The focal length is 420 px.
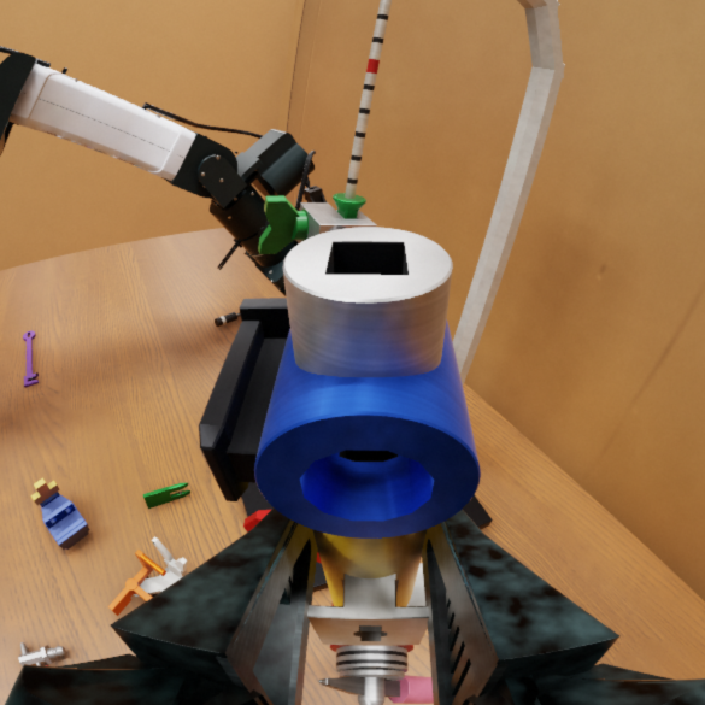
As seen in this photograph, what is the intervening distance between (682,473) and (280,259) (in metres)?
0.536

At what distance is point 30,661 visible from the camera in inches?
7.87

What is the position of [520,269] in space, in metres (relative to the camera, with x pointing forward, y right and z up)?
(0.478, 0.205, 0.103)

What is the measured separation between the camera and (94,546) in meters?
0.314

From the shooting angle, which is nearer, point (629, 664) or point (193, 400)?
point (629, 664)

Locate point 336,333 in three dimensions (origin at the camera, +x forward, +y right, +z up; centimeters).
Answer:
(4.8, -0.2, 0.2)

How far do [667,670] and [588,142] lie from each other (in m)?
0.566

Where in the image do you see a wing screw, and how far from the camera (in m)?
[288, 225], 0.240 m

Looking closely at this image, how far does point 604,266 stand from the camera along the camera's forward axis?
382 mm

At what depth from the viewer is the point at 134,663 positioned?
0.039 m

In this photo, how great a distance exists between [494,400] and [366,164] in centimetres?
45.2

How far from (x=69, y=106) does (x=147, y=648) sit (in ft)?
1.325

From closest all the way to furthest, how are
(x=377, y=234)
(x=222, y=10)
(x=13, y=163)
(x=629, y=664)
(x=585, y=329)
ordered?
(x=377, y=234) < (x=629, y=664) < (x=585, y=329) < (x=13, y=163) < (x=222, y=10)

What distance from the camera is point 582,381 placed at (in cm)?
43.4

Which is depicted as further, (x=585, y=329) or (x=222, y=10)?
(x=222, y=10)

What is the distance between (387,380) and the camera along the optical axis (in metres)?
0.051

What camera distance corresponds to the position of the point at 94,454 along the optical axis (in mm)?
398

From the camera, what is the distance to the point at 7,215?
0.641 meters
